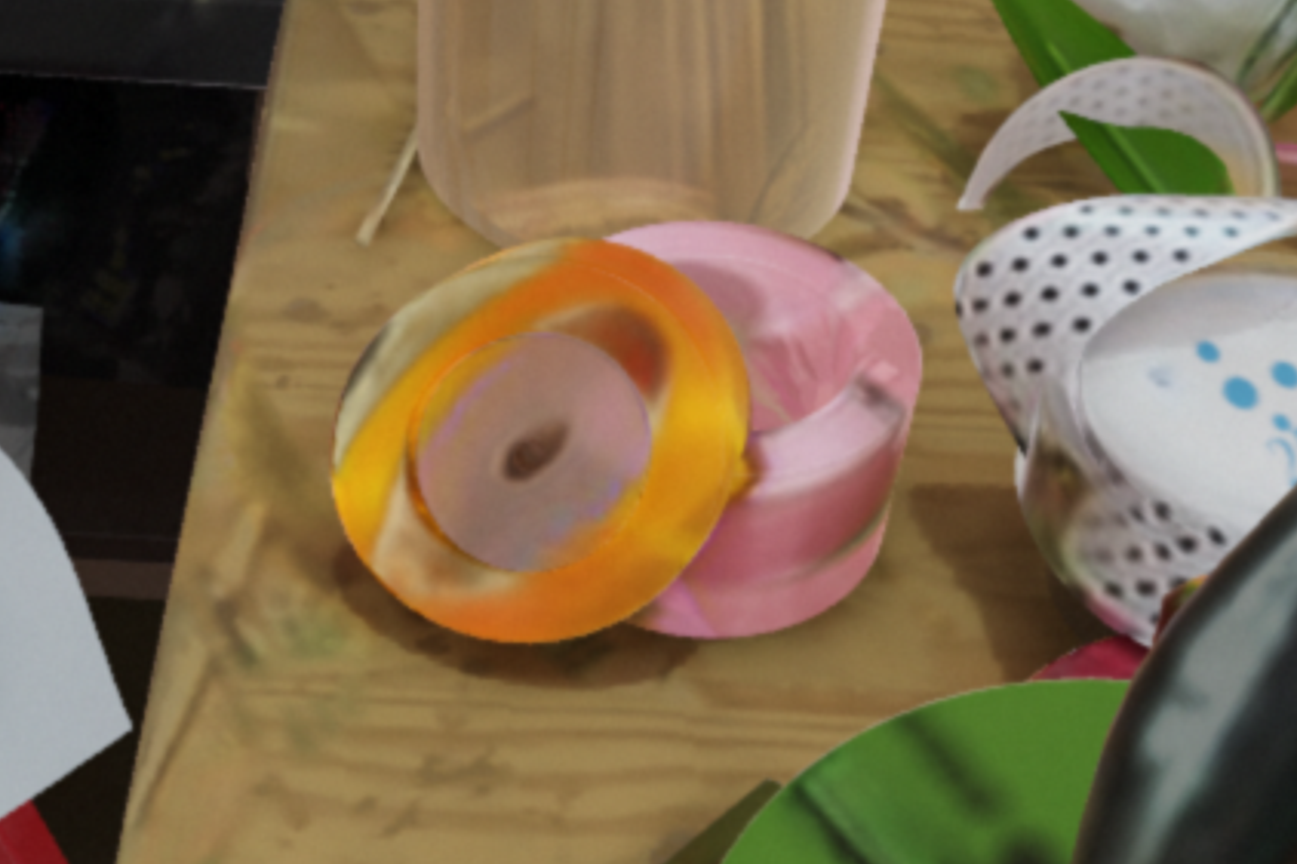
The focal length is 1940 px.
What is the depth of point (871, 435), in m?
0.32
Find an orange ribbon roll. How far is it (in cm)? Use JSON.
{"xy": [474, 447], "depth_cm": 31.8}
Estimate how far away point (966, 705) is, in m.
0.20
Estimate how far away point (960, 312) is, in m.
0.33
